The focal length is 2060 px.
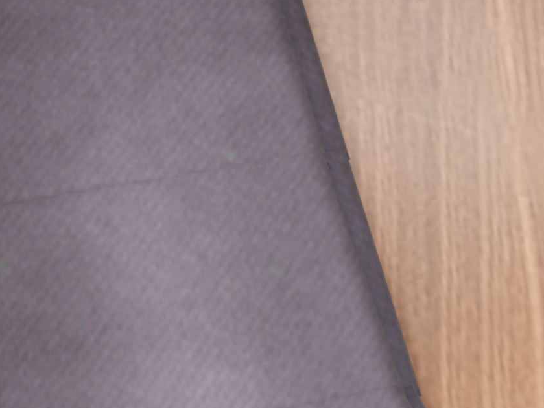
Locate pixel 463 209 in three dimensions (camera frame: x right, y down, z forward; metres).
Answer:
(0.060, 0.002, 0.643)

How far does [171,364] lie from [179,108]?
84 millimetres

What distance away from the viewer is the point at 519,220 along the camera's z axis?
64.4 cm

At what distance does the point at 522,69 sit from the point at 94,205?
0.147 m

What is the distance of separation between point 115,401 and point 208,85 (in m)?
0.107

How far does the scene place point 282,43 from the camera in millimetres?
649

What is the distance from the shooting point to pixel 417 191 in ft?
2.113

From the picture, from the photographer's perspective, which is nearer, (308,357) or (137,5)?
(308,357)

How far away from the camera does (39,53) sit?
25.20 inches

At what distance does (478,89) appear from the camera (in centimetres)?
66.0

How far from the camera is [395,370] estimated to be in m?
0.612

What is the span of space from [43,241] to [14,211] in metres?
0.013

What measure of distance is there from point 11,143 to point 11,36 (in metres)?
0.036

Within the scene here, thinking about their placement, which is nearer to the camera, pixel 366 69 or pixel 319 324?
pixel 319 324

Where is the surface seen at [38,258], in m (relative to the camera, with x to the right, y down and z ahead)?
(-0.070, 0.016, 0.614)

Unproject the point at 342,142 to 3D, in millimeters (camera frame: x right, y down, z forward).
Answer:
(22, -19, 643)

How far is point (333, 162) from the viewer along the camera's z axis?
64.0 centimetres

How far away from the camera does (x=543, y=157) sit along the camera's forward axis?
65.3 centimetres

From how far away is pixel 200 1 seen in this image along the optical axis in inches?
25.68

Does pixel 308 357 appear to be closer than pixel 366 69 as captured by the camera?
Yes

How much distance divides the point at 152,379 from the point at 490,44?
161mm
